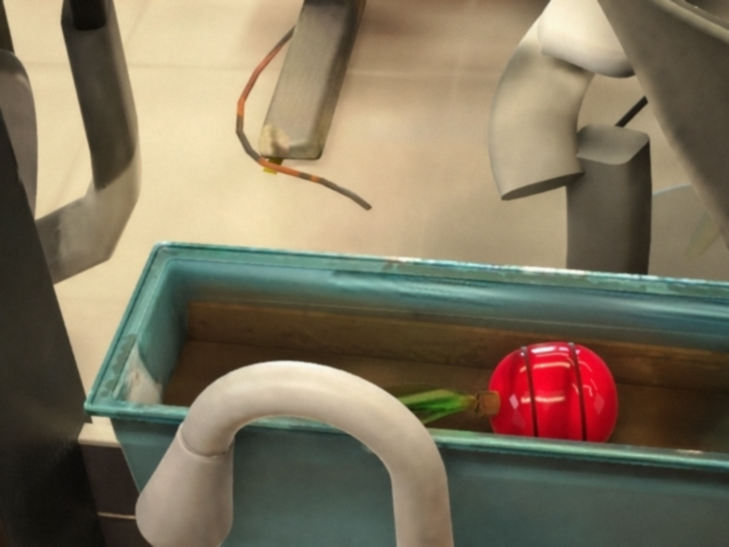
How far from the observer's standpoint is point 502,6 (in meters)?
2.234

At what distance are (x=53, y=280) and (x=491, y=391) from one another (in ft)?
2.111

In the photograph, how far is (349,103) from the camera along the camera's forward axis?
211.5 cm

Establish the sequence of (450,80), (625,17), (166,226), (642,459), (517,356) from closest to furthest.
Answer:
(642,459) < (517,356) < (625,17) < (166,226) < (450,80)

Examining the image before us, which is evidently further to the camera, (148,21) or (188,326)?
(148,21)

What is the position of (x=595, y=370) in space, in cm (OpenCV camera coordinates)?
(8.9, 3.8, 73.4)

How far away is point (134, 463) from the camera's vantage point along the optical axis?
2.473ft

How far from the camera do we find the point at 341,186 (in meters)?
2.001

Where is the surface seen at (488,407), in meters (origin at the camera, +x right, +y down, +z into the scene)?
(0.048, 0.052, 0.732)

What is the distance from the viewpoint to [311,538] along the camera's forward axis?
2.523ft

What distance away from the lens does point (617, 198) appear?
101.1 centimetres

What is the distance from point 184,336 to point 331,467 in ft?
0.378

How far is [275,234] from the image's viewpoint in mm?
1957

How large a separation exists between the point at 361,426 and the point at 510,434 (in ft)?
0.307

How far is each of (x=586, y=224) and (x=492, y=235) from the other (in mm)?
895

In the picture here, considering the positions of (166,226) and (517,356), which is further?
(166,226)

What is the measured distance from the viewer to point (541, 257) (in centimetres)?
189.4
